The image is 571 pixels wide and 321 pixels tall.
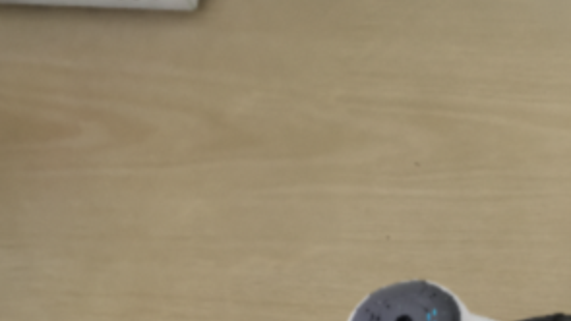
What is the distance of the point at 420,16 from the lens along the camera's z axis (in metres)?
2.311

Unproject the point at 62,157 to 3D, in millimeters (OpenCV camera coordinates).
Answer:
(-180, -2, 2308)

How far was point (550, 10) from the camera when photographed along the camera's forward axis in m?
2.290

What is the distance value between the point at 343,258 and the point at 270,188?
91 mm

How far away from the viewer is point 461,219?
2.207 m

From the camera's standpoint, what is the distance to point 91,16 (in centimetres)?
237.5

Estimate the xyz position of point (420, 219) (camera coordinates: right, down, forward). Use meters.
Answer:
(0.106, 0.046, 2.214)

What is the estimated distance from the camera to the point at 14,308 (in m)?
2.244

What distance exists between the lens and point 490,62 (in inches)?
89.59

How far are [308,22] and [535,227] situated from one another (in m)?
0.277

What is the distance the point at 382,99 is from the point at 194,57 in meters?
0.166

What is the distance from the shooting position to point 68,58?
7.734ft

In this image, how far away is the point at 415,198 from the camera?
222.5 cm

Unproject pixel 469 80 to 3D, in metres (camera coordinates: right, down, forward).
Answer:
(0.147, -0.064, 2.271)

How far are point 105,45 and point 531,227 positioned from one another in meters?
0.405

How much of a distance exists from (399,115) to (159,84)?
8.05 inches

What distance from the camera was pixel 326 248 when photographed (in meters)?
2.217
